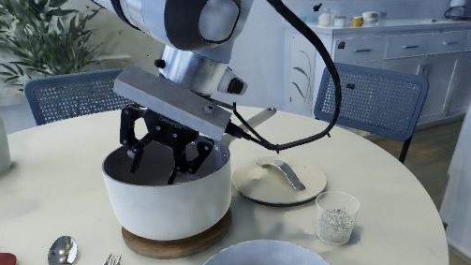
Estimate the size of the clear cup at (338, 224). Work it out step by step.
True size ≈ 8.8 cm
Edges: (338, 191), (338, 244)
Size in pixels = 244 − 191 = 53 px
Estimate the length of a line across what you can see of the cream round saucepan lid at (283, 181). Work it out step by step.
True size ≈ 19.8 cm
Edges: (232, 181), (327, 181)
Size in pixels = 327 − 232 = 95 px
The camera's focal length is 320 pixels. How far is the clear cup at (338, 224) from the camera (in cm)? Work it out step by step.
Distance = focal length × true size / size in pixels = 320 × 8.8 / 53 = 53.1 cm
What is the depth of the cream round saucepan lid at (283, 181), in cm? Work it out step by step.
Distance = focal length × true size / size in pixels = 320 × 19.8 / 95 = 66.7 cm
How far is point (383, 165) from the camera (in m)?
0.764
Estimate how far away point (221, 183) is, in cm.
49.0
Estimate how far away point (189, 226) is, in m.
0.477
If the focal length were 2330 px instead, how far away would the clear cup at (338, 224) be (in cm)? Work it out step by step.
Distance = focal length × true size / size in pixels = 2330 × 8.8 / 53 = 386.9 cm
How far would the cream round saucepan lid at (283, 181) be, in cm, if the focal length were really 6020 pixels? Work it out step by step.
Distance = focal length × true size / size in pixels = 6020 × 19.8 / 95 = 1254.7 cm
